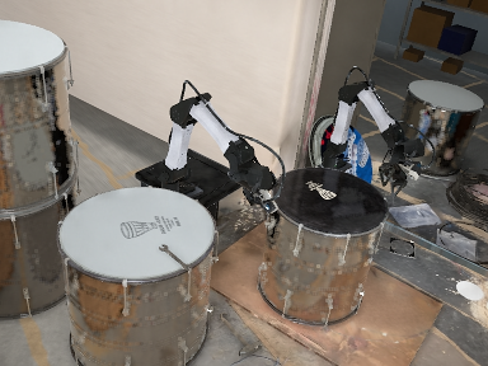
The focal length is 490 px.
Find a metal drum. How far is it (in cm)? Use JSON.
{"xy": [313, 217], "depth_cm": 169.1}
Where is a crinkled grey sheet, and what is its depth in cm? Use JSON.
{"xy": [416, 216], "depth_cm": 260.3}
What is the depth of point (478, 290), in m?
2.20
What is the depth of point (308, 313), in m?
1.84
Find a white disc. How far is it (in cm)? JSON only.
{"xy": [463, 289], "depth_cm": 218.9}
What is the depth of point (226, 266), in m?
2.08
